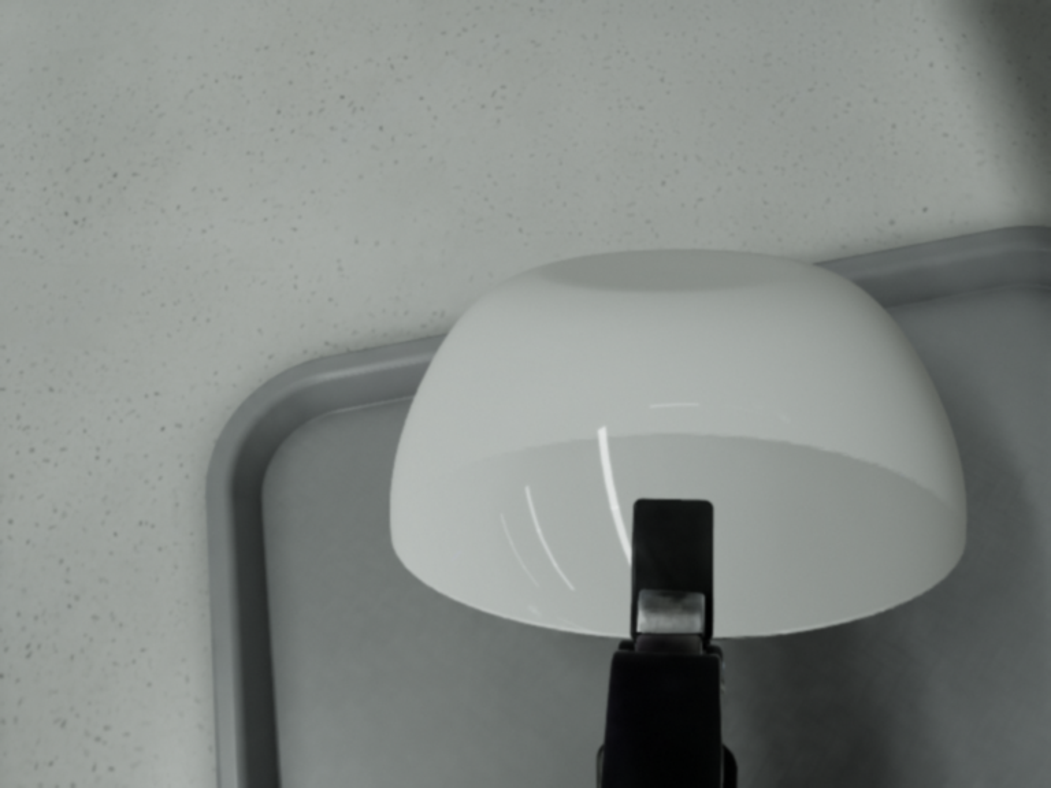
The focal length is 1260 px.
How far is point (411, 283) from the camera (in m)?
0.59
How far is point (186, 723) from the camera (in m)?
0.51
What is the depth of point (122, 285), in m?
0.61
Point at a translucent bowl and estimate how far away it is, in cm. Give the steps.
Location: (475, 500)
Edges: (398, 444), (956, 444)
Span in pixels = 956 - 398 = 558 px
Real span: about 17.5 cm
Depth = focal length * real span / span in pixels = 1260 * 17.5 / 558 = 39.5 cm
